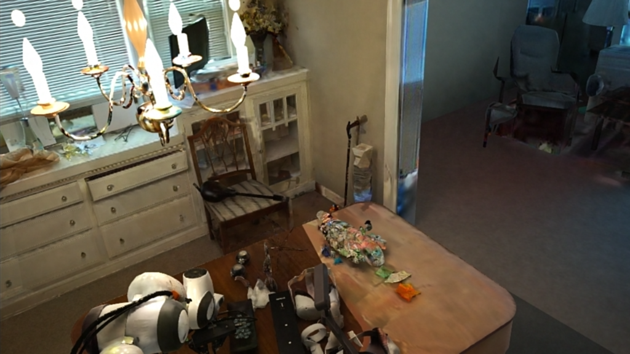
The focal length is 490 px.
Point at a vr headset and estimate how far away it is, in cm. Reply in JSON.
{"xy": [306, 310], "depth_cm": 184.7}
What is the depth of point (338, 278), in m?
2.106
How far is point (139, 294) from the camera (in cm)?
108.1
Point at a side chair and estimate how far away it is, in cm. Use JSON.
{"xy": [248, 209], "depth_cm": 324.5}
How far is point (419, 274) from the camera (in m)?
2.105
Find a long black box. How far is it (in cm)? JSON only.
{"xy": [286, 325], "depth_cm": 179.1}
